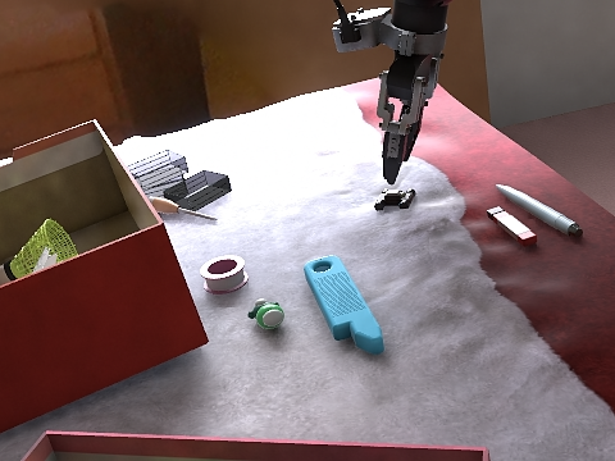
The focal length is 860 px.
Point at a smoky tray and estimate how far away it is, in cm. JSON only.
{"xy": [203, 192], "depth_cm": 96.7}
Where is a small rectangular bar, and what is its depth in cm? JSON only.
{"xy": [508, 219], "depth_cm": 79.4}
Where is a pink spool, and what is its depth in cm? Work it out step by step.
Location: (227, 268)
Edges: (205, 279), (243, 270)
Size in pixels = sqrt((243 - 205)^2 + (279 - 270)^2) = 39 px
Physical size ≈ 3.6 cm
Depth = focal length * physical size / size in pixels = 860 * 3.6 / 39 = 79.4 cm
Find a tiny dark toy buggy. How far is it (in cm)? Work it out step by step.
Location: (383, 199)
Edges: (376, 200), (414, 196)
Size in pixels = sqrt((414 - 376)^2 + (200 - 196)^2) = 38 px
Physical size ≈ 3.9 cm
Depth = focal length * physical size / size in pixels = 860 * 3.9 / 38 = 88.3 cm
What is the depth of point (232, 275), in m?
0.781
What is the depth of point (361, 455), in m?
0.453
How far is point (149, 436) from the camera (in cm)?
49.0
